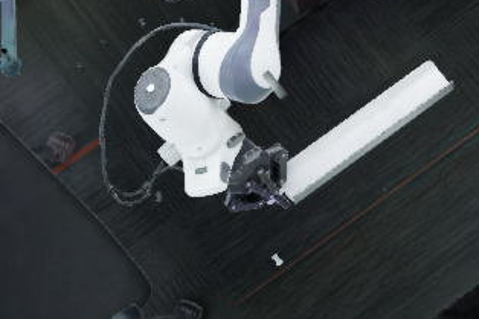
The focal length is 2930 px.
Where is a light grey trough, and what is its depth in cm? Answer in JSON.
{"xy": [421, 90], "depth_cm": 452.2}
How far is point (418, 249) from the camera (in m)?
5.558
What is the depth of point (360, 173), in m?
5.608
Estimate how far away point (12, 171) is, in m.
5.192
